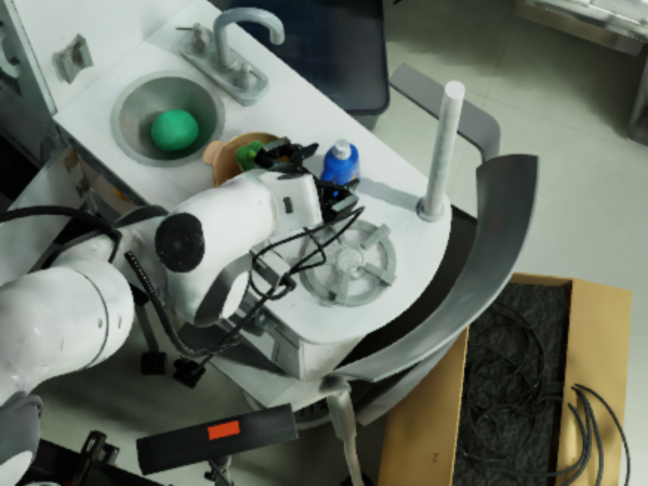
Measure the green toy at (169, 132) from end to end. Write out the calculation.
True size ≈ 6.7 cm
Edges: (154, 140), (194, 120)
Size in the image = √((194 - 154)² + (140 - 120)²) = 45 px
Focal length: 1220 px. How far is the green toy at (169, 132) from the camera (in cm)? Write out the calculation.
Depth = focal length × true size / size in the image = 1220 × 6.7 / 45 = 181.6 cm
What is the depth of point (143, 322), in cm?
230.5
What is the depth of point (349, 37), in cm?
278.5
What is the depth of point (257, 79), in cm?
184.7
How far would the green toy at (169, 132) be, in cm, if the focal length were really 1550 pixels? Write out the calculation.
Depth = focal length × true size / size in the image = 1550 × 6.7 / 45 = 230.8 cm
